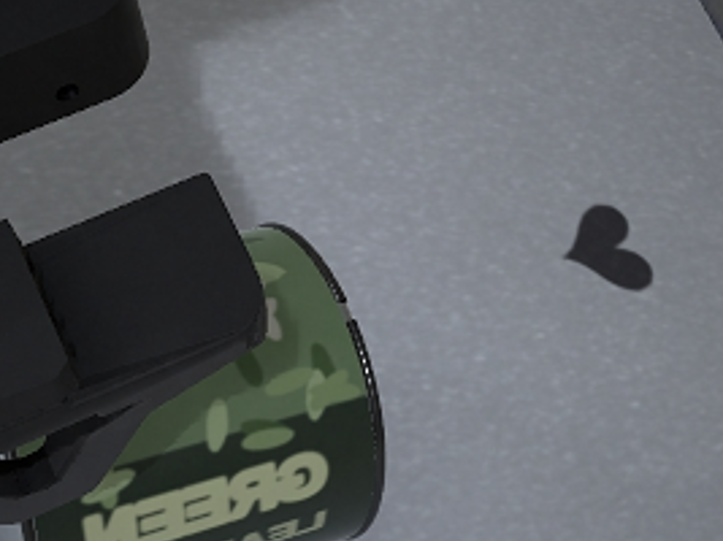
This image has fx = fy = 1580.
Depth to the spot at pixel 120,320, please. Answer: 16.7 cm
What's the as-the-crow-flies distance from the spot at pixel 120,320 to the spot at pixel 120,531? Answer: 14.7 cm
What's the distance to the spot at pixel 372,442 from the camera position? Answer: 32.8 cm
